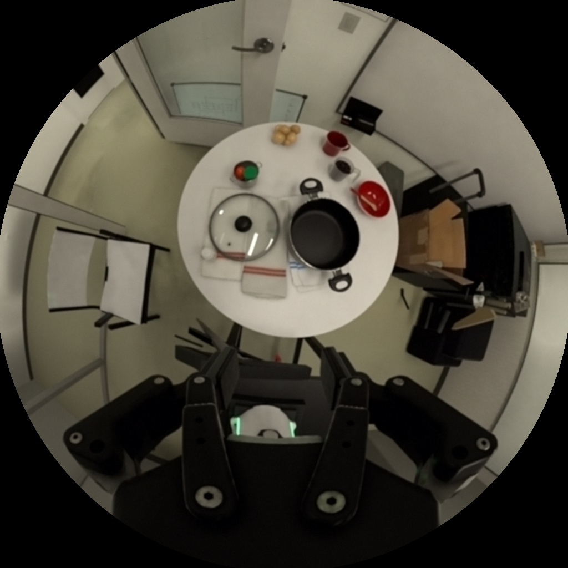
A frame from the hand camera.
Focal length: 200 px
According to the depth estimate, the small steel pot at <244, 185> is 63.0 centimeters from the camera.
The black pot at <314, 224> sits 69.2 centimeters from the camera.
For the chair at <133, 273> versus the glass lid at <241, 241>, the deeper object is the chair.
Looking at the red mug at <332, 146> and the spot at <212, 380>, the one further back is the red mug at <332, 146>.
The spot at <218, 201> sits 64.2 centimeters from the camera.
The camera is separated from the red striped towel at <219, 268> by 65.6 centimeters.
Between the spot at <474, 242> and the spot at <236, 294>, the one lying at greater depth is the spot at <474, 242>.
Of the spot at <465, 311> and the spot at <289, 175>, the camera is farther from the spot at <465, 311>.
